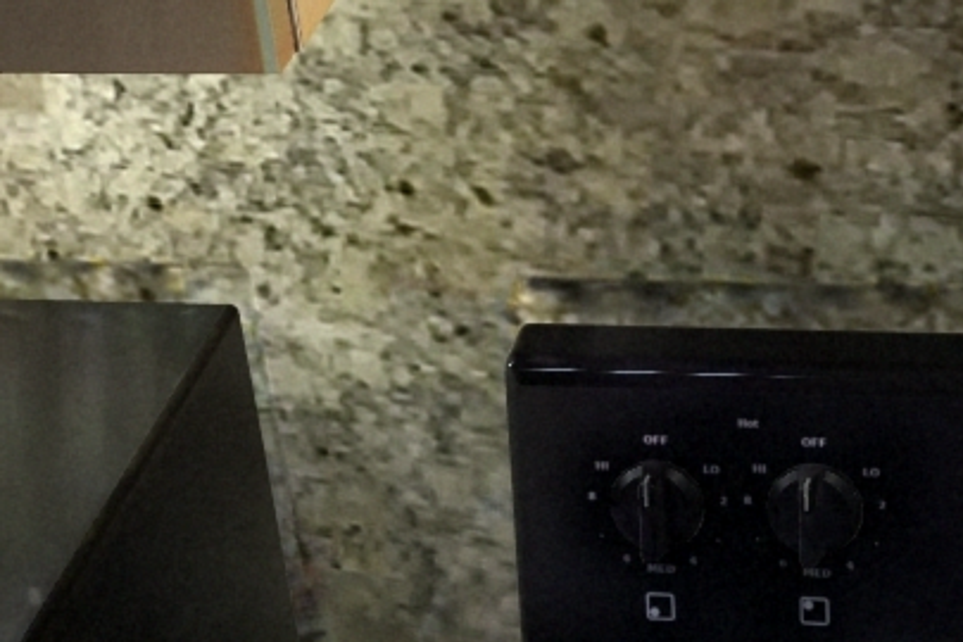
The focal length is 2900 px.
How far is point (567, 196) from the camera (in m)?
1.380
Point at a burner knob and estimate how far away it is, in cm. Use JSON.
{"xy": [828, 514], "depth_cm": 130.7}
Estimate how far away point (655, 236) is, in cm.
138.2
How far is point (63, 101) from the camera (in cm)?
140.7
